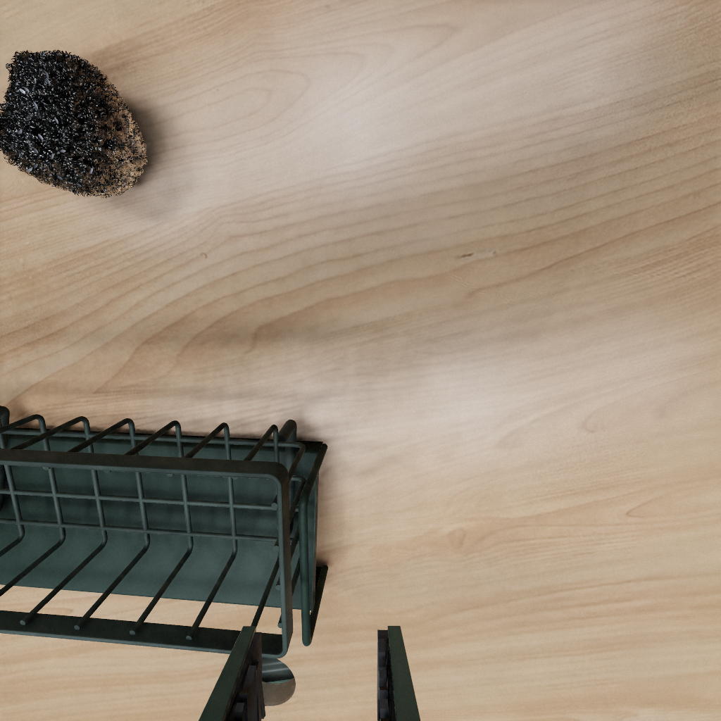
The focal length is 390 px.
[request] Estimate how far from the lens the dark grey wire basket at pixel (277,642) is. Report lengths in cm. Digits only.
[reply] 17.3
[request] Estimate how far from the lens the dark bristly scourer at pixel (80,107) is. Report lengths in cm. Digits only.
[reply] 16.6
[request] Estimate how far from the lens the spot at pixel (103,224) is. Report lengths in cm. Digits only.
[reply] 22.6
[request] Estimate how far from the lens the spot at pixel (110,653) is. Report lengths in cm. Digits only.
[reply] 30.2
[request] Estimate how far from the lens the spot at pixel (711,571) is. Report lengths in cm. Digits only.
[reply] 24.2
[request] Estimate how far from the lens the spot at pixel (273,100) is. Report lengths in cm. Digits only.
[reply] 20.4
